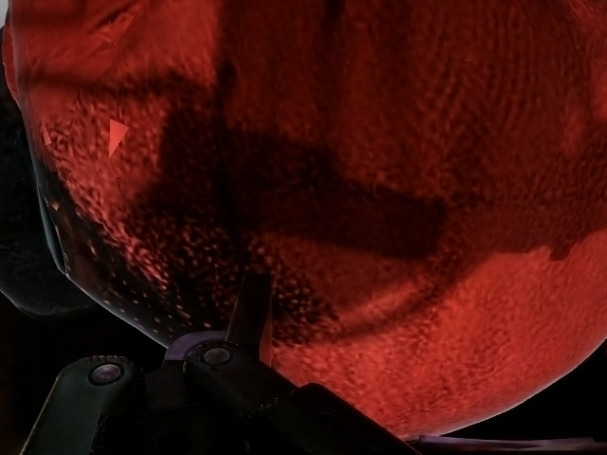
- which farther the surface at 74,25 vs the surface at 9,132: The surface at 9,132
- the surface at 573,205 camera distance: 0.192 meters
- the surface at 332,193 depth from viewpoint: 0.189 meters
